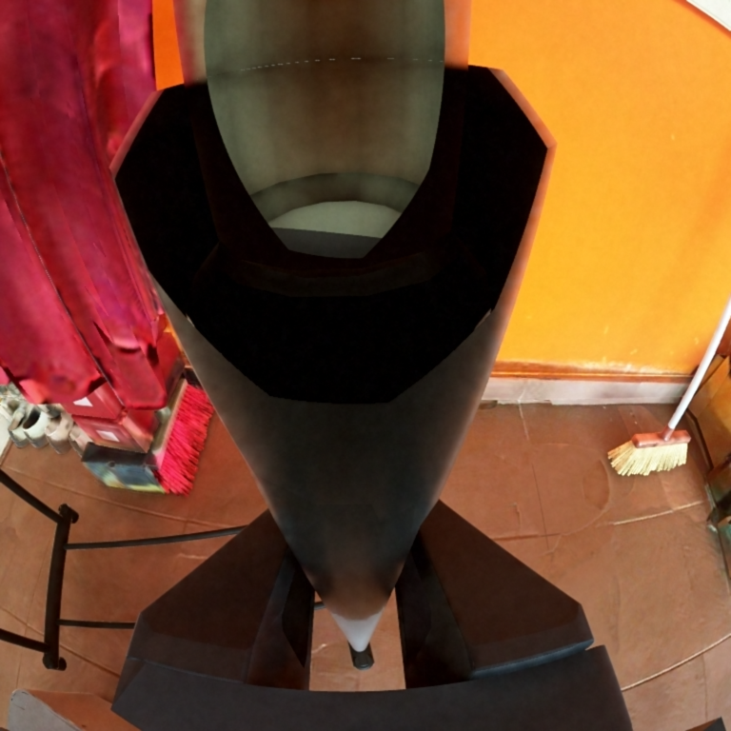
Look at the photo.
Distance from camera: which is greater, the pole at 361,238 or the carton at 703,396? the carton
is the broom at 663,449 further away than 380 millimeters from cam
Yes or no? yes
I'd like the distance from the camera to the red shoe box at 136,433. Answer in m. 0.648 meters
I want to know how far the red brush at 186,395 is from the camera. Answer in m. 0.839 meters
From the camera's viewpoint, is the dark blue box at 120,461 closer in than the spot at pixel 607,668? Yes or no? no
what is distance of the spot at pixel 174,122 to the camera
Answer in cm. 2.0 centimeters
